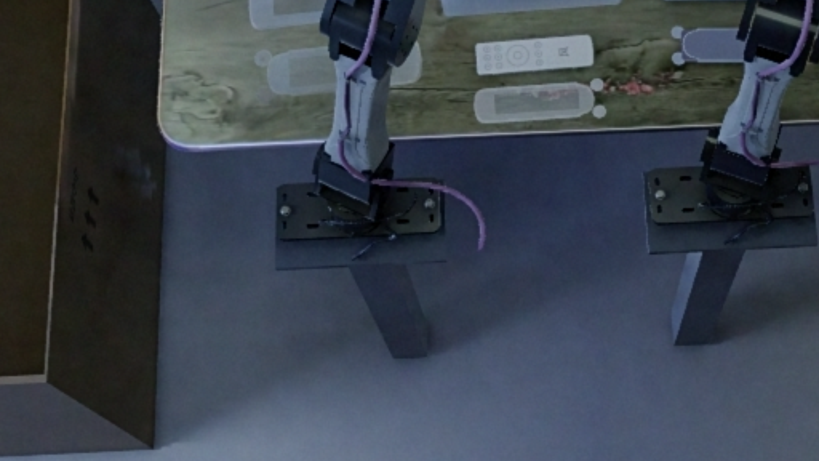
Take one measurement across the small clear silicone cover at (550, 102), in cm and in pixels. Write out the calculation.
Physical size ≈ 15.3 cm
Opposite edges: (475, 109), (594, 98)
Apparent size = √((594 - 475)² + (109 - 98)²) = 120 px
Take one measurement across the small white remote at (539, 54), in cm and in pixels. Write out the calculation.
Physical size ≈ 15.0 cm
Opposite edges: (476, 59), (593, 50)
Apparent size = √((593 - 476)² + (59 - 50)²) = 117 px
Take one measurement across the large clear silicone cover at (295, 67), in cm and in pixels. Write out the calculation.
Physical size ≈ 6.2 cm
Opposite edges: (294, 49), (297, 95)
Apparent size = √((297 - 294)² + (95 - 49)²) = 46 px
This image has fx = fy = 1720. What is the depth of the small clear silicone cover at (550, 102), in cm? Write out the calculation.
Depth = focal length · physical size / apparent size = 1720 · 15.3 / 120 = 219.3 cm
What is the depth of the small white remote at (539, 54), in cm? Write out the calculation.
Depth = focal length · physical size / apparent size = 1720 · 15.0 / 117 = 220.5 cm
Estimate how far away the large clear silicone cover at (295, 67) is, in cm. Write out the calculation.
Depth = focal length · physical size / apparent size = 1720 · 6.2 / 46 = 231.8 cm
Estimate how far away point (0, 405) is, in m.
2.327
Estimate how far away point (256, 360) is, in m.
2.818
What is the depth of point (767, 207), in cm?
210.6
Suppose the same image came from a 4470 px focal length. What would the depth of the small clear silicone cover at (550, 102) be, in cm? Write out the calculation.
Depth = focal length · physical size / apparent size = 4470 · 15.3 / 120 = 569.9 cm
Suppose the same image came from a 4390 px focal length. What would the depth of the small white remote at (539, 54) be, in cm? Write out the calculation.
Depth = focal length · physical size / apparent size = 4390 · 15.0 / 117 = 562.8 cm
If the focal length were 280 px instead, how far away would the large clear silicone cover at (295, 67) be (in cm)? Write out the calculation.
Depth = focal length · physical size / apparent size = 280 · 6.2 / 46 = 37.7 cm
